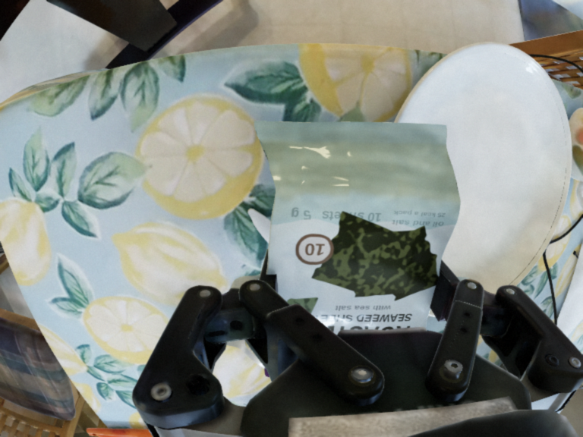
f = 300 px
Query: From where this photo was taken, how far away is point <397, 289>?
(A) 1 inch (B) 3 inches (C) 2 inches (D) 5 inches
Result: (D)
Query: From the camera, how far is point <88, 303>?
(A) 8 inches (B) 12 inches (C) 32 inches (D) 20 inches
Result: (A)
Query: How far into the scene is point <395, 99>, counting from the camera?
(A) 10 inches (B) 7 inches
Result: (B)
